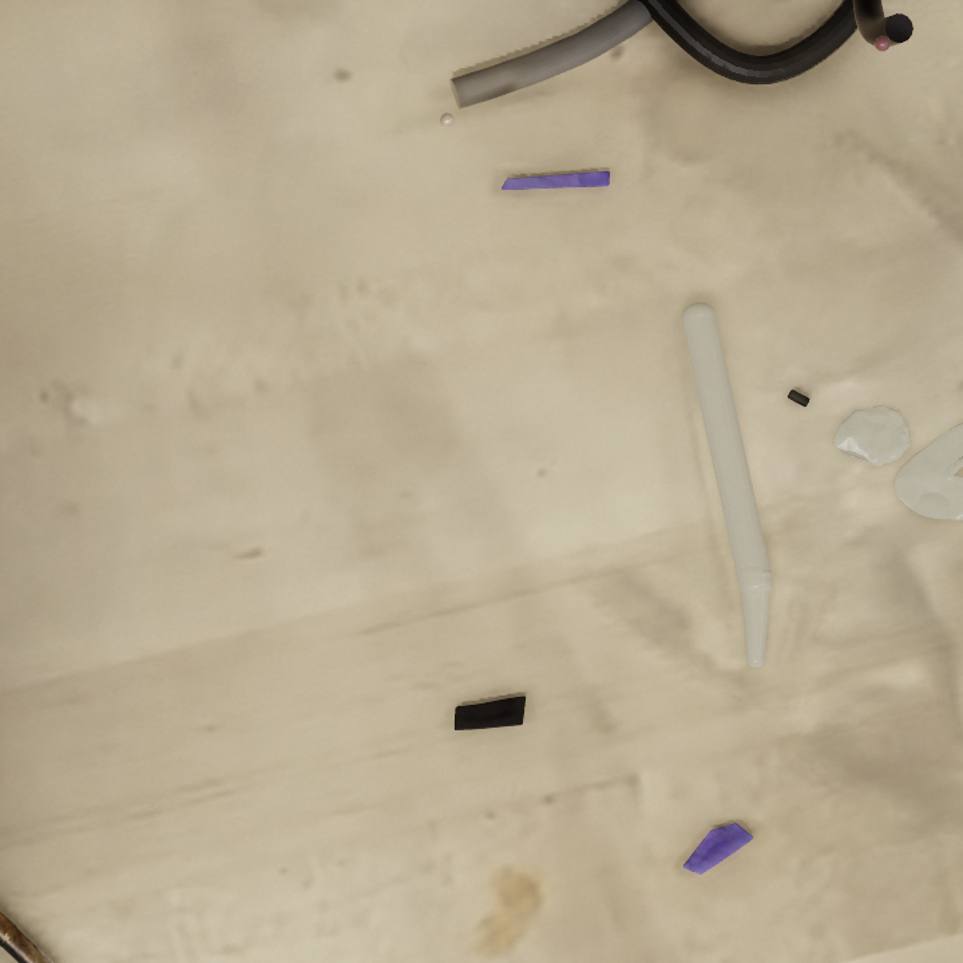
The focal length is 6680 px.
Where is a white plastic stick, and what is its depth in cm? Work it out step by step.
Position in the image: (738, 519)
Edge pixels: (699, 302), (765, 647)
Span in the image = √((765 − 699)² + (647 − 302)²) = 351 px
Physical span ≈ 7.1 cm
Distance = focal length × physical span / span in the image = 6680 × 7.1 / 351 = 135.1 cm
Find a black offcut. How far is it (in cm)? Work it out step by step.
Position in the image: (484, 718)
Edge pixels: (454, 717), (524, 710)
Span in the image = √((524 − 454)² + (717 − 710)²) = 70 px
Physical span ≈ 1.4 cm
Distance = focal length × physical span / span in the image = 6680 × 1.4 / 70 = 133.6 cm
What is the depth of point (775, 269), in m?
1.354
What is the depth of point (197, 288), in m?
1.348
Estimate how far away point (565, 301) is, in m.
1.351
